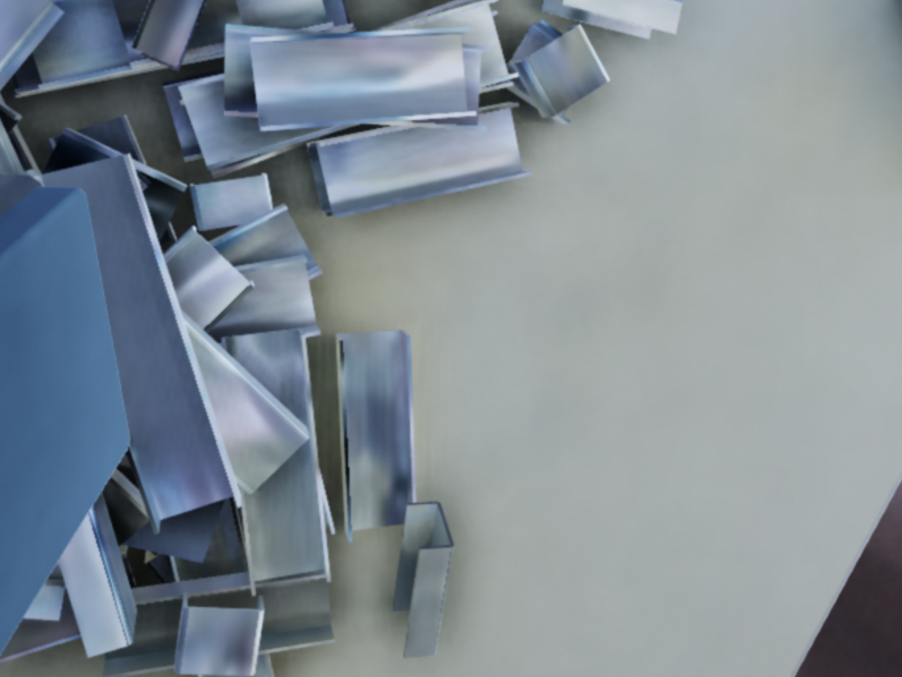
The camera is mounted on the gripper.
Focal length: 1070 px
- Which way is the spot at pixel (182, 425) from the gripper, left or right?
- To grasp the spot at pixel (182, 425), the jaws have to slide left.
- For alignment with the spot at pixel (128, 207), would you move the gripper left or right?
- In this image, the spot at pixel (128, 207) sits on the gripper's left.
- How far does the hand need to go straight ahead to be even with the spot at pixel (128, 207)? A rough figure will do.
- In the pointing direction, the distance still to close between the jaws and the spot at pixel (128, 207) is 7 cm.
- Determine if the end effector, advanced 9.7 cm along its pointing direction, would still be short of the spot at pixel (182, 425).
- No
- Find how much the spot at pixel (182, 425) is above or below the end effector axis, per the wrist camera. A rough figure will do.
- In the wrist camera image, the vertical offset of the spot at pixel (182, 425) from the gripper's pointing line is 5 cm down.
